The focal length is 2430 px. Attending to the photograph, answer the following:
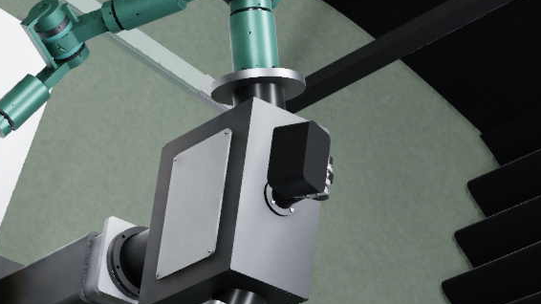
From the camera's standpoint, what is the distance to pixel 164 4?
4243 mm

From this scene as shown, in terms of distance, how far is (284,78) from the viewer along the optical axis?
13.717 ft

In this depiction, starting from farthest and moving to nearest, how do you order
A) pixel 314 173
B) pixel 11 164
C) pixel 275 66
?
pixel 11 164 > pixel 275 66 > pixel 314 173

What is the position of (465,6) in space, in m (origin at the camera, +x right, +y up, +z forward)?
(0.432, 0.324, 5.406)

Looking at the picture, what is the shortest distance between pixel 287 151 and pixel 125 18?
1.674 feet

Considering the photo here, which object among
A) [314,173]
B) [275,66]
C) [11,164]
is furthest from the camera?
[11,164]

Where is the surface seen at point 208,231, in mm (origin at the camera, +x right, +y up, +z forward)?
(-103, -133, 4055)

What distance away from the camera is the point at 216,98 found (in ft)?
13.96

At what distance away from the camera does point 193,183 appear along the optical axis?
416.0 centimetres

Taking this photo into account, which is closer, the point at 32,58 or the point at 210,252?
the point at 210,252

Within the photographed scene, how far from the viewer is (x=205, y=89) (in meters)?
5.94

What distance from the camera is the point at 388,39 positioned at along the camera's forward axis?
5628mm

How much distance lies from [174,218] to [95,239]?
0.32 meters

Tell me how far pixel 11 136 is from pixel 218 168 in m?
0.79

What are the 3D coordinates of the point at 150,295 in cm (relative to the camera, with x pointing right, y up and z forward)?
(-20.6, -24.7, 415.3)

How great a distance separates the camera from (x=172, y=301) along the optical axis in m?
4.12

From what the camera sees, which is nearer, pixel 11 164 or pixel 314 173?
pixel 314 173

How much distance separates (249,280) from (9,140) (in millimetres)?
940

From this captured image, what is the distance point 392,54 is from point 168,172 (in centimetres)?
147.6

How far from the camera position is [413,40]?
5566 millimetres

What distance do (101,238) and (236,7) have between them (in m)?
0.51

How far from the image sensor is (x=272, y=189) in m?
4.05
